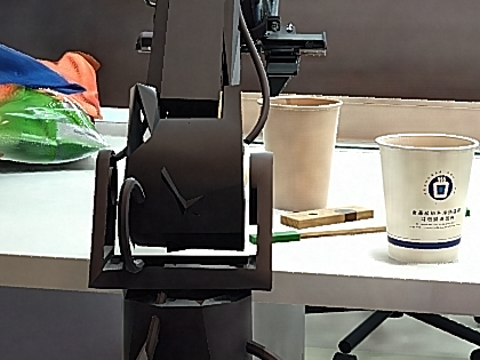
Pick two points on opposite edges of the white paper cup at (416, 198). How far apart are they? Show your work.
Real size ≈ 6.1 cm
Edge pixels: (384, 198), (467, 198)
Size in pixels = 467 - 384 = 83 px
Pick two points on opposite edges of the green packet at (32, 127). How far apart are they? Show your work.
Real size ≈ 7.2 cm
Edge pixels: (18, 100), (52, 163)
Size in pixels = √((52 - 18)² + (163 - 100)²) = 72 px
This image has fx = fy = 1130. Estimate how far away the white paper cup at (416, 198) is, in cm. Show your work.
Depth = focal length · real size / size in pixels = 1130 · 6.1 / 83 = 83.0 cm
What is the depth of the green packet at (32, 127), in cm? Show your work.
Depth = focal length · real size / size in pixels = 1130 · 7.2 / 72 = 113.0 cm
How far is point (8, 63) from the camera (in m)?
1.229
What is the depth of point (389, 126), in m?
1.430
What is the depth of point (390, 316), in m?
2.983
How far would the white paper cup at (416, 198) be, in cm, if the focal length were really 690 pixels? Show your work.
Depth = focal length · real size / size in pixels = 690 · 6.1 / 83 = 50.7 cm
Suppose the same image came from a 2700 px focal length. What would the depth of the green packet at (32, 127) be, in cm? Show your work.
Depth = focal length · real size / size in pixels = 2700 · 7.2 / 72 = 270.0 cm
